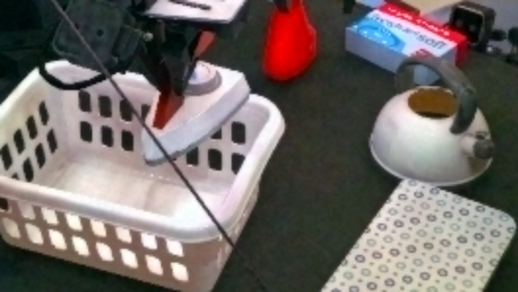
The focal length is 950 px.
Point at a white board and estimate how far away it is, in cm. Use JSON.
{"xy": [448, 271], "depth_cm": 82.7}
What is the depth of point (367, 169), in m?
1.002
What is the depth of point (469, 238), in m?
0.859
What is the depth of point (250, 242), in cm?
92.4
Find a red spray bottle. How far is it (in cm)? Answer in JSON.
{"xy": [291, 34], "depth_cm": 112.1}
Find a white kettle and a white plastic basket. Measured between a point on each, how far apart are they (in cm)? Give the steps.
White kettle: at (450, 149), depth ≈ 94.4 cm
White plastic basket: at (79, 204), depth ≈ 82.1 cm
Difference across the image ≈ 35.6 cm
Depth difference = 94.4 - 82.1 = 12.3 cm
Total distance = √(difference across the image² + depth difference²) = √(35.6² + 12.3²) = 37.7 cm
